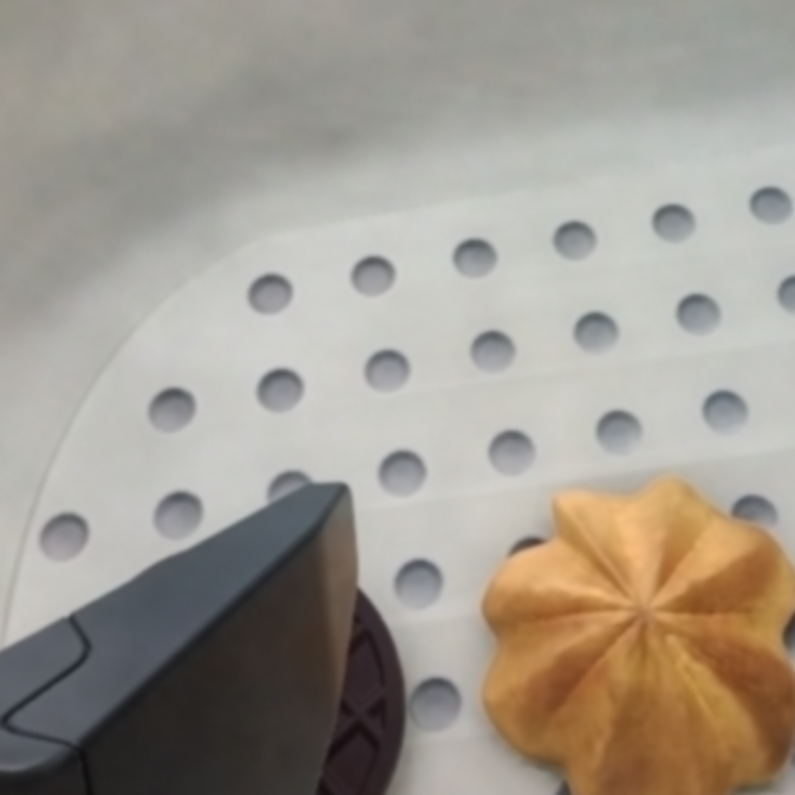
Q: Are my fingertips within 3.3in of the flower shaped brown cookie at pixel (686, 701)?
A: yes
